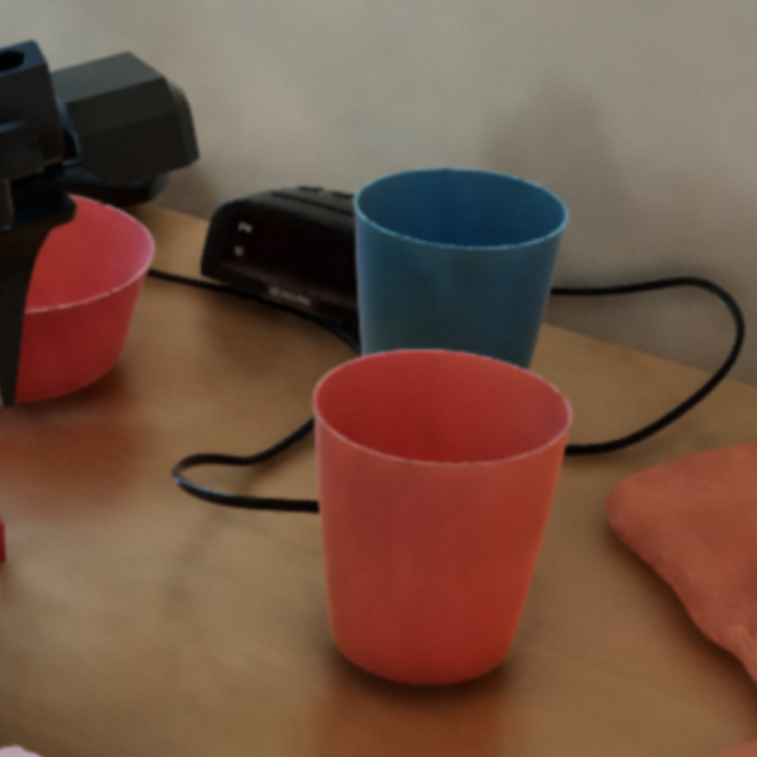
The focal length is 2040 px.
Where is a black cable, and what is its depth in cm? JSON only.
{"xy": [623, 442], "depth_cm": 75.7}
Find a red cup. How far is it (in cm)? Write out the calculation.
Pixel: (466, 444)
Edges: (441, 349), (441, 684)
Size in pixels = 684 - 349 = 335 px
True size ≈ 10.6 cm
Distance = focal length * true size / size in pixels = 2040 * 10.6 / 335 = 64.5 cm
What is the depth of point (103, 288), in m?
0.84
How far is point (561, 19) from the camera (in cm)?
81.6
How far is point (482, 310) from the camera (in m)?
0.72
